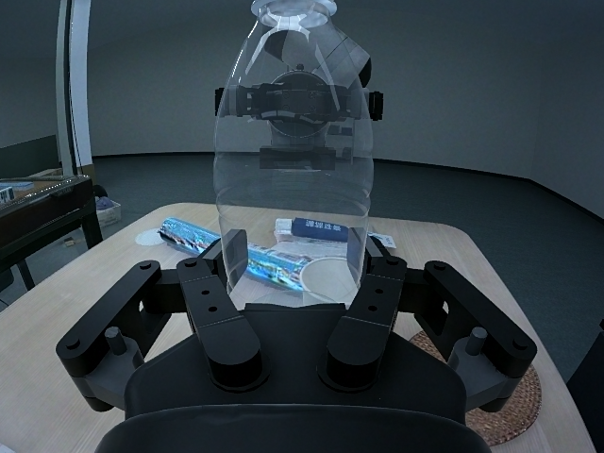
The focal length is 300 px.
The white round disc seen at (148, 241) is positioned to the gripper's left.
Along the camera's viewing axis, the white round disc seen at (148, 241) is 48cm out.
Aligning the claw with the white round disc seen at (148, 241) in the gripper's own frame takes 27cm left and 13cm down.
